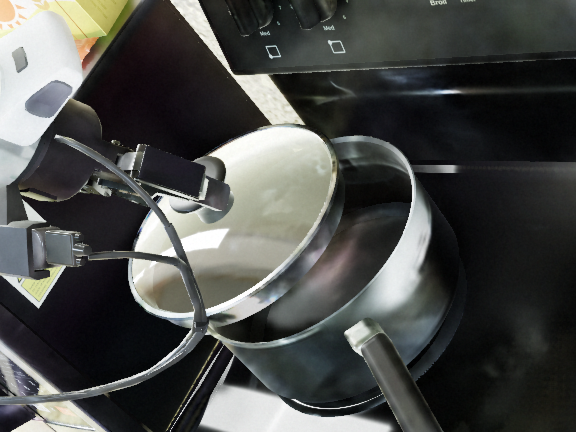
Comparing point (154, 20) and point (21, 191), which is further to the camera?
point (154, 20)

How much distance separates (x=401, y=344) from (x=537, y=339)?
0.326 ft

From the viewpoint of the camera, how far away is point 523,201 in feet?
3.277

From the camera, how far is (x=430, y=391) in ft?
3.026

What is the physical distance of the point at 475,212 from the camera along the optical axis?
40.26 inches

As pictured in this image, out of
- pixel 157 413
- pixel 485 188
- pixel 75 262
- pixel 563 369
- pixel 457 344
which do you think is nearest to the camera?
pixel 75 262

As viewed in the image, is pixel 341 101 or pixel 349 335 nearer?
pixel 349 335

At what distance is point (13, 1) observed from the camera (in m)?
1.090

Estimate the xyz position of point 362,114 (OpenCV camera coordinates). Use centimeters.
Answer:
(6.6, -8.9, 108.8)

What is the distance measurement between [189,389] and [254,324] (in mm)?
128

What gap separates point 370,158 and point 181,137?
198 millimetres

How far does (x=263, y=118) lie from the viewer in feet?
3.917

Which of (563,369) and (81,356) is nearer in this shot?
(563,369)

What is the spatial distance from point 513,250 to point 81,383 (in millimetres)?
380

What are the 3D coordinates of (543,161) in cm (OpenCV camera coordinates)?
(20.9, -4.5, 100.8)

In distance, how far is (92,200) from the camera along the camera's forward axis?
105.3 cm

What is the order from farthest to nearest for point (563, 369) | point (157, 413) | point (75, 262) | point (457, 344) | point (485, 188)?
point (157, 413), point (485, 188), point (457, 344), point (563, 369), point (75, 262)

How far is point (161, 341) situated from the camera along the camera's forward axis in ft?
3.651

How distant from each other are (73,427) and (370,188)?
1.126ft

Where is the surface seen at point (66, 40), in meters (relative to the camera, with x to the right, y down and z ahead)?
(-0.147, -0.117, 0.825)

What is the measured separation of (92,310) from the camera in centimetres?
105.7

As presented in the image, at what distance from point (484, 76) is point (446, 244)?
0.134m

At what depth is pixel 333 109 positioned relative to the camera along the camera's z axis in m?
1.105
